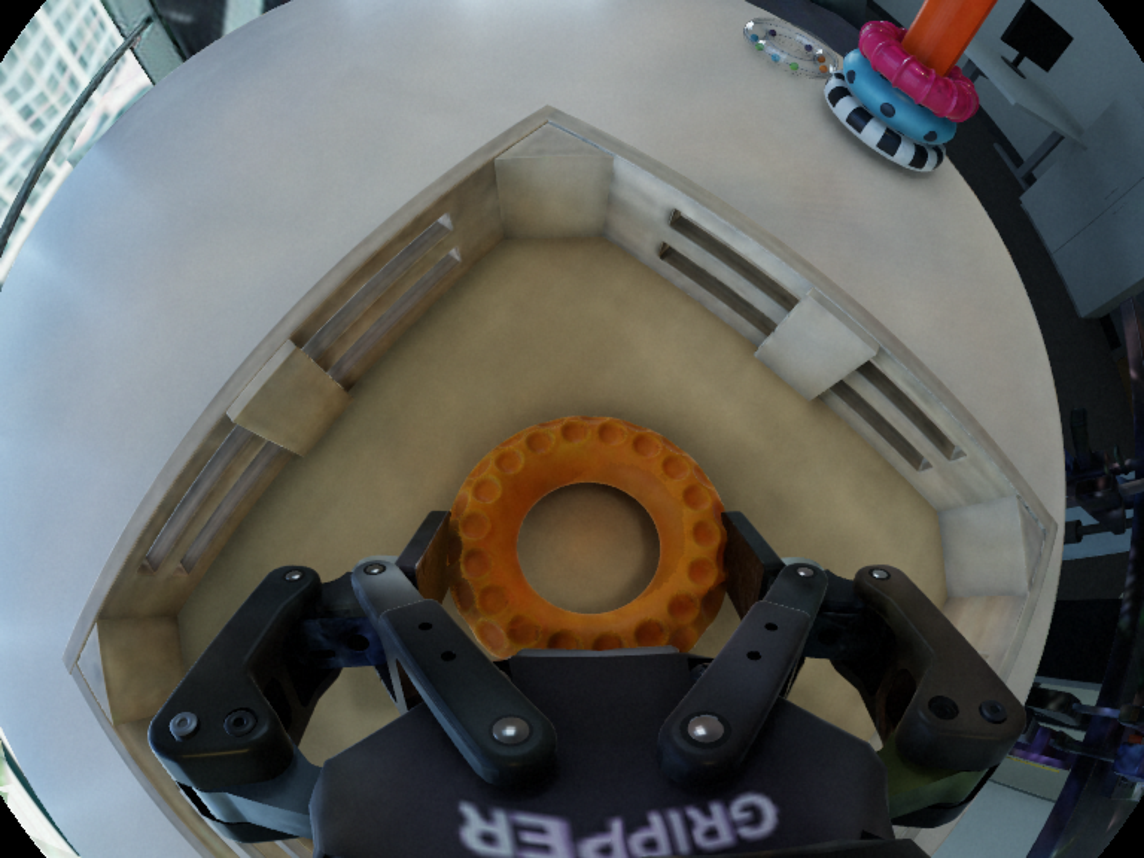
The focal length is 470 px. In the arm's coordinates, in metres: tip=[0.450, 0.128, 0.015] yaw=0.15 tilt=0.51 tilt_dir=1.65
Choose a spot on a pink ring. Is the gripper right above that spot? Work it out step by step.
Pink ring: pixel (897, 70)
Where the gripper would land: (585, 531)
Error right in the image ≈ 0.192 m
Error up in the image ≈ 0.251 m
Image right, in the arm's axes = (cos(yaw), sin(yaw)) = (cos(0.15), sin(0.15)) = (0.989, 0.149)
Image up, in the arm's axes = (-sin(yaw), cos(yaw)) = (-0.149, 0.989)
Move = error right · image right + error up · image up = 0.192 · (0.989, 0.149) + 0.251 · (-0.149, 0.989) = (0.152, 0.277) m
New position = tip + move = (0.450, 0.128) + (0.152, 0.277) = (0.602, 0.405) m
Distance to move = √(0.152² + 0.277²) = 0.316 m
Lined up (within 0.02 m)? 0.316 ≥ 0.02, so no
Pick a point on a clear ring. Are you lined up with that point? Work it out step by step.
Clear ring: pixel (770, 40)
Where the gripper would land: (585, 531)
Error right in the image ≈ 0.145 m
Error up in the image ≈ 0.343 m
Image right, in the arm's axes = (cos(yaw), sin(yaw)) = (cos(0.15), sin(0.15)) = (0.989, 0.149)
Image up, in the arm's axes = (-sin(yaw), cos(yaw)) = (-0.149, 0.989)
Move = error right · image right + error up · image up = 0.145 · (0.989, 0.149) + 0.343 · (-0.149, 0.989) = (0.092, 0.361) m
New position = tip + move = (0.450, 0.128) + (0.092, 0.361) = (0.542, 0.489) m
Distance to move = √(0.092² + 0.361²) = 0.373 m
Lined up (within 0.02 m)? 0.373 ≥ 0.02, so no
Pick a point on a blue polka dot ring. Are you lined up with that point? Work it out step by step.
Blue polka dot ring: pixel (882, 90)
Where the gripper would land: (585, 531)
Error right in the image ≈ 0.193 m
Error up in the image ≈ 0.256 m
Image right, in the arm's axes = (cos(yaw), sin(yaw)) = (cos(0.15), sin(0.15)) = (0.989, 0.149)
Image up, in the arm's axes = (-sin(yaw), cos(yaw)) = (-0.149, 0.989)
Move = error right · image right + error up · image up = 0.193 · (0.989, 0.149) + 0.256 · (-0.149, 0.989) = (0.153, 0.282) m
New position = tip + move = (0.450, 0.128) + (0.153, 0.282) = (0.603, 0.410) m
Distance to move = √(0.153² + 0.282²) = 0.321 m
Lined up (within 0.02 m)? 0.321 ≥ 0.02, so no
